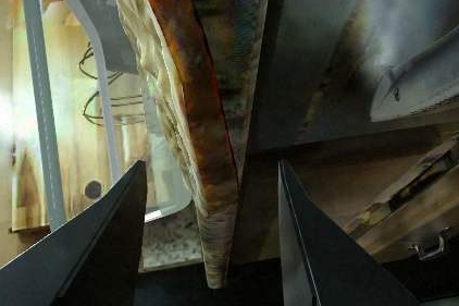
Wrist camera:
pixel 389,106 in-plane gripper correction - right 0.082 m; up 0.001 m
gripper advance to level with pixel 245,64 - 0.005 m
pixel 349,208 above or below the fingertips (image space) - below
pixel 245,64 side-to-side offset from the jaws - right 0.012 m
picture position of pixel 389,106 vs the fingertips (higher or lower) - higher
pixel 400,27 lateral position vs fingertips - right 0.077 m
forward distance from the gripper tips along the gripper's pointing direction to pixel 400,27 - 0.054 m
